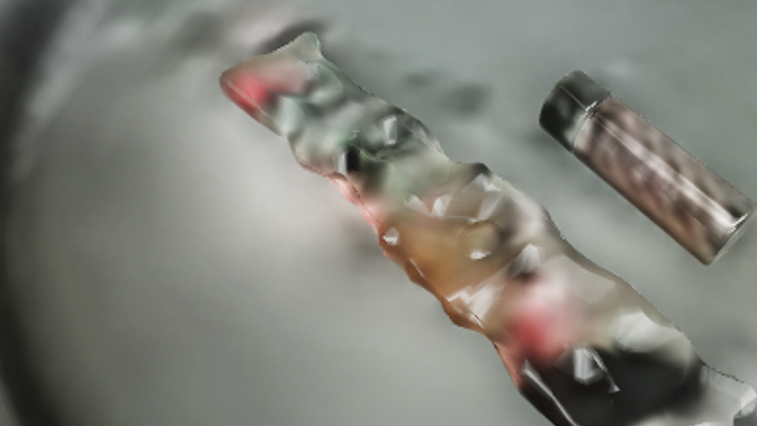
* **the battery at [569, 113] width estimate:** 1.5 centimetres.
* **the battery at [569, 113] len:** 4.9 centimetres.
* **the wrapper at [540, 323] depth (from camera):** 10.9 centimetres.
